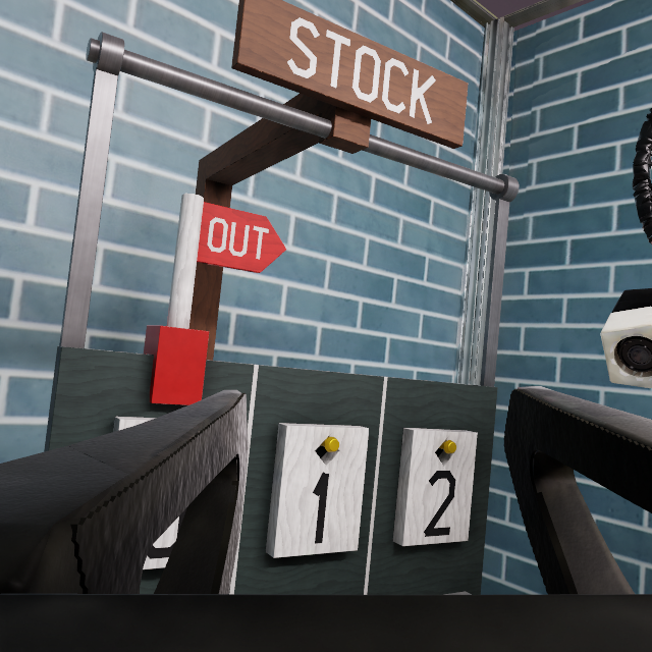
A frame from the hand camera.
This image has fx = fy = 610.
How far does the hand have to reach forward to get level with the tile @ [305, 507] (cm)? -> 16.1
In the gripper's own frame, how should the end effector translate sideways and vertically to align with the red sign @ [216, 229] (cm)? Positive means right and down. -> [-6.6, 1.6]
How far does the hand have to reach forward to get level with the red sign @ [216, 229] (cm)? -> 20.6
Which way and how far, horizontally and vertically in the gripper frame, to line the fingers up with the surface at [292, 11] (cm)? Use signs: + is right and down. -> [-2.7, -8.5]
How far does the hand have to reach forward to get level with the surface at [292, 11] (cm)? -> 25.5
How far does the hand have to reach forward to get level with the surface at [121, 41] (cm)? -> 21.0
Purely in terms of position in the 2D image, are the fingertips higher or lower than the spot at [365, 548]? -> higher
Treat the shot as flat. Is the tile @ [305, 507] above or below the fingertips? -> below
